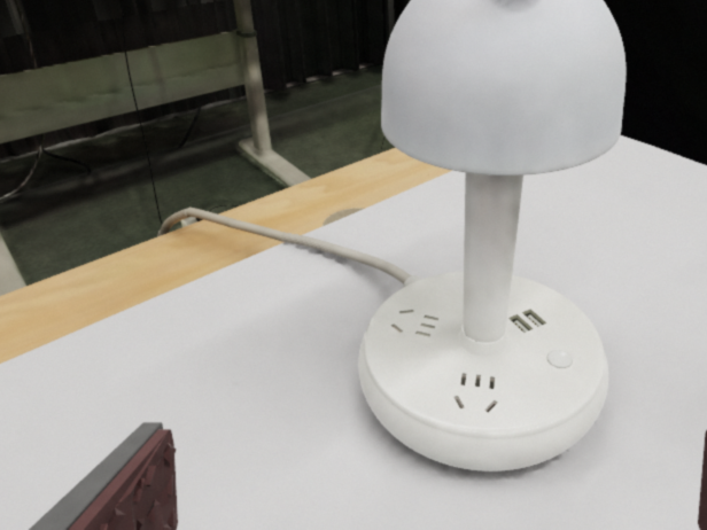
Question: In gripper-forward terms, how far away is the white lamp power cord at (233, 224) from the tips, in millimeters?
Answer: In the pointing direction, the distance still to close between the jaws and the white lamp power cord at (233, 224) is 331 millimetres.

Question: For pointing straight at the white table lamp at (537, 67), is the needed shift up or down in the camera frame?
Answer: The gripper, to aim squarely at the white table lamp at (537, 67), must move in the image up.

Question: Work out how far left or right the white lamp power cord at (233, 224) is from the claw. Give it in millimeters.
Answer: For the fingers to line up with the white lamp power cord at (233, 224), the hand should shift 129 millimetres left.

Question: The gripper must shift which way to line up with the point at (706, 269), left or right?
Answer: Relative to my fingers, the point at (706, 269) is on my right.

Question: In this image, is the point at (496, 242) less than 80 millimetres from the tips of the fingers?
Answer: No

Question: Is the white table lamp at (537, 67) to your left, gripper-wise?
Answer: No

Question: Hey, is the point at (567, 62) within 70 millimetres of your fingertips right now?
Answer: No

